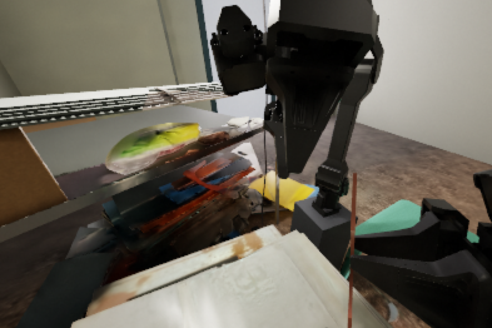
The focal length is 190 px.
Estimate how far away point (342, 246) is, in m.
0.626
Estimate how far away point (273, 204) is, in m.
1.132
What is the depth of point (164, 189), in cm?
78.7
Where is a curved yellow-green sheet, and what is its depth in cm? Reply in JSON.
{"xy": [127, 150], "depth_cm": 43.5}
